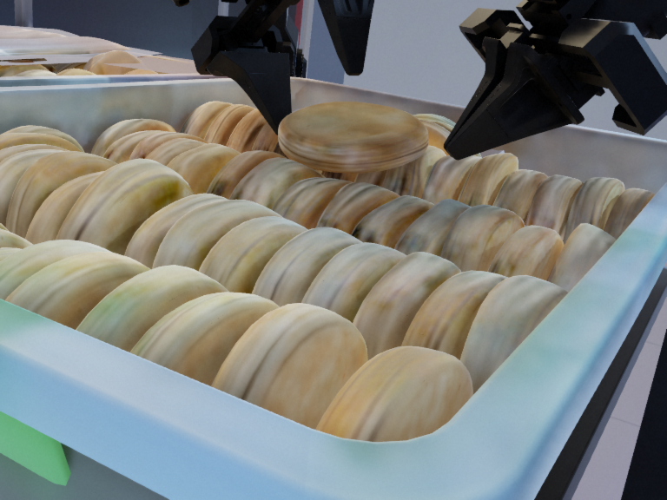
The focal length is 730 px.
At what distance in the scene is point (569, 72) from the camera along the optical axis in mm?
420

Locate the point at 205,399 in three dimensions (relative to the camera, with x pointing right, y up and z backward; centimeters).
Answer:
(-2.4, -2.8, -13.7)

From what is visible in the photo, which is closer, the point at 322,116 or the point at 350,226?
the point at 350,226

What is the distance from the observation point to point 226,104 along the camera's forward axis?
0.627 meters

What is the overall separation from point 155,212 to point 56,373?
0.764 ft

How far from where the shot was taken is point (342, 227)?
0.401 meters

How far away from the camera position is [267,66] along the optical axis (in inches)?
21.40

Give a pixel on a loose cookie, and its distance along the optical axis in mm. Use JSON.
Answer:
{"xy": [353, 148], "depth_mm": 454}

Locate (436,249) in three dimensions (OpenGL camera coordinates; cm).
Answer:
(5.3, 0.0, -37.7)

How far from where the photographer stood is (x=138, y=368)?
14.5 centimetres

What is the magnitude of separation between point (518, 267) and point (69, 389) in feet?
0.829

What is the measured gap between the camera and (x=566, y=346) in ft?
0.586

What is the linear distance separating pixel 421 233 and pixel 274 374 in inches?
7.68

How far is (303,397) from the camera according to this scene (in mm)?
211

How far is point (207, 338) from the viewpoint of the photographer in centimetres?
21.0

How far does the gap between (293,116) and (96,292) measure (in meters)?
0.287

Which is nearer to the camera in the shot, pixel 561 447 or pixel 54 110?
pixel 561 447

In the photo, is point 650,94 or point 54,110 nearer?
point 650,94
